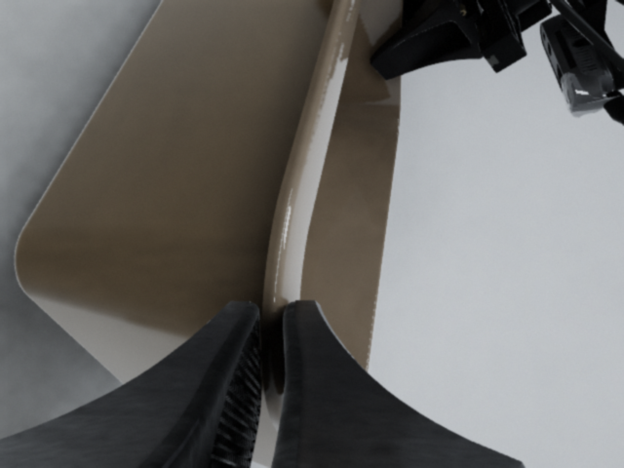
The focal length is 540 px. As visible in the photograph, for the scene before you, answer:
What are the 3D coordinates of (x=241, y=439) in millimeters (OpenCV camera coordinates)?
(-12, 34, 88)

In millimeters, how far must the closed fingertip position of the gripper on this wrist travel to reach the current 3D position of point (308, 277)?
227

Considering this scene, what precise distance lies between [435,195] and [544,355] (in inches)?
6.76

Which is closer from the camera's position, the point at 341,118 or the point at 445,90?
the point at 341,118

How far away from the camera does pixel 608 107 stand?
327 millimetres

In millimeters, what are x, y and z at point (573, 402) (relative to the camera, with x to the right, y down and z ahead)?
(184, 118, 378)

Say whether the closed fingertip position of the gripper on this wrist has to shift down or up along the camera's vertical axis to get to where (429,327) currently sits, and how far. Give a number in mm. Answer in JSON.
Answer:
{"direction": "down", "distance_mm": 51}

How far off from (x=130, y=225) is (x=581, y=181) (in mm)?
456

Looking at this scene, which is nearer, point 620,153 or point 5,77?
point 5,77

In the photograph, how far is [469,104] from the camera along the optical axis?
0.566 meters

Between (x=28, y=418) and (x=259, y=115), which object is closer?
(x=259, y=115)

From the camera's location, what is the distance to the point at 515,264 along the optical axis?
448 millimetres

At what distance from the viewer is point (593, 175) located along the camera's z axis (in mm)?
491

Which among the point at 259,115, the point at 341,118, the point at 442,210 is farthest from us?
the point at 442,210

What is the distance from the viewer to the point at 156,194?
14.6 centimetres

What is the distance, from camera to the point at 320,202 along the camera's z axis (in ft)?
1.226

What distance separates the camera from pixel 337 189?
382 millimetres

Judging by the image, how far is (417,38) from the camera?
0.358 m

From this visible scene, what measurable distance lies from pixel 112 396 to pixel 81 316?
102mm

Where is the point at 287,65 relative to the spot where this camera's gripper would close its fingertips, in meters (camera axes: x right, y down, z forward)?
(0.000, -0.073, 0.051)

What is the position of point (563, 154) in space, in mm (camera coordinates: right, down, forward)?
(238, -75, 510)

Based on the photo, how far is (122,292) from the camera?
0.140 metres

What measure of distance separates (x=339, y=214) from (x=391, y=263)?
114mm

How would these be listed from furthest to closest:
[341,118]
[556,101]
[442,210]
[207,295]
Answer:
1. [556,101]
2. [442,210]
3. [341,118]
4. [207,295]

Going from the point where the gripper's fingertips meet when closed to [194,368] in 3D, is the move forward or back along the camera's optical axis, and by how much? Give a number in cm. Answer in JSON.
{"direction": "back", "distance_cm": 3.7}

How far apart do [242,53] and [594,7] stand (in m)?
0.267

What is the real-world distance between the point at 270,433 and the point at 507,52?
0.785ft
